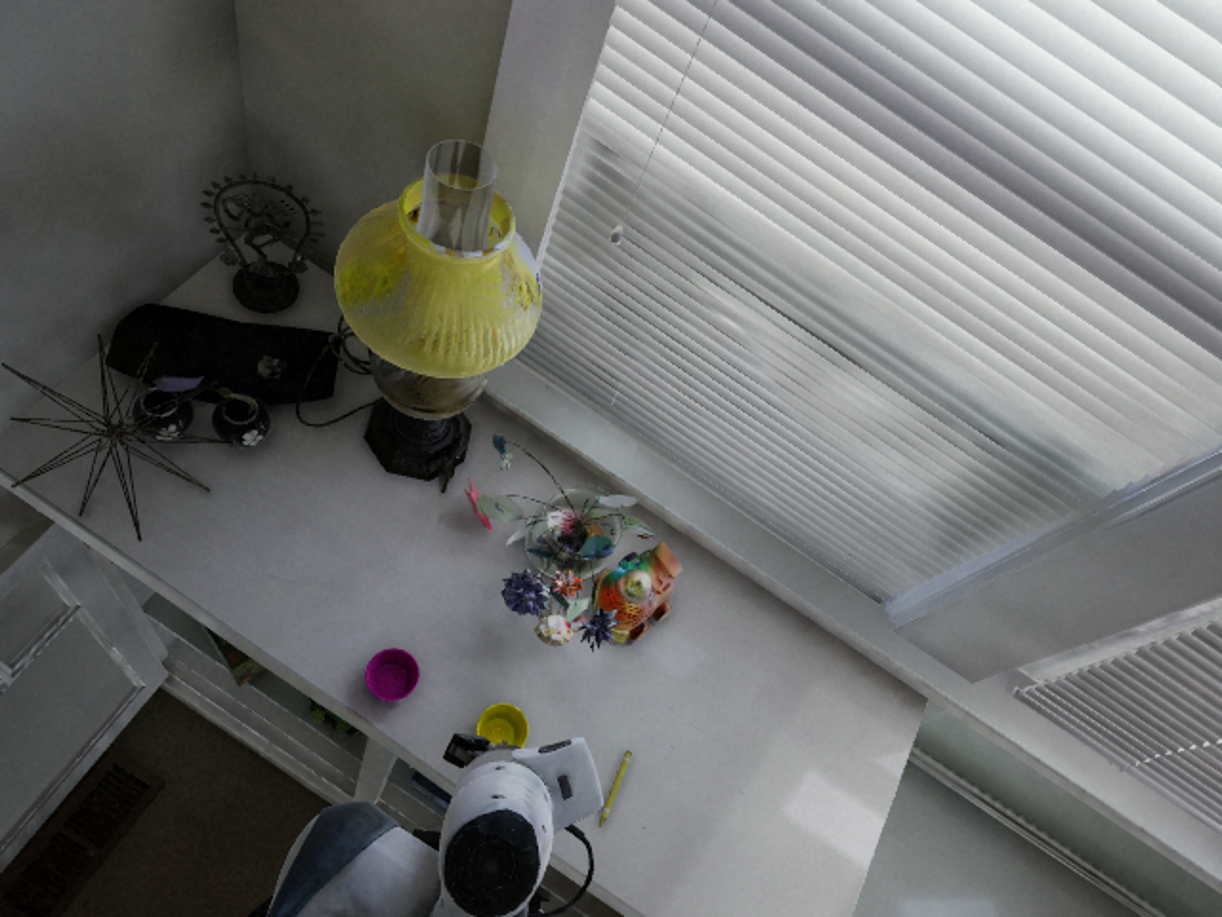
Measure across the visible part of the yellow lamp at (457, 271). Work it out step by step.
True size ≈ 18.9 cm
Edges: (349, 326), (523, 239)
Size in pixels = √((523 - 349)² + (326 - 239)²) = 195 px
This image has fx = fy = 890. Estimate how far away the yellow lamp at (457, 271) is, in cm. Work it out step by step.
Depth = focal length · true size / size in pixels = 890 · 18.9 / 195 = 86.3 cm
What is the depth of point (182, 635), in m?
1.625
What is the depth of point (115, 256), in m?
1.035
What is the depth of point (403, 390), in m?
1.000
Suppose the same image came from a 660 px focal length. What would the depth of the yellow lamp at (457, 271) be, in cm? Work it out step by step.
Depth = focal length · true size / size in pixels = 660 · 18.9 / 195 = 64.0 cm
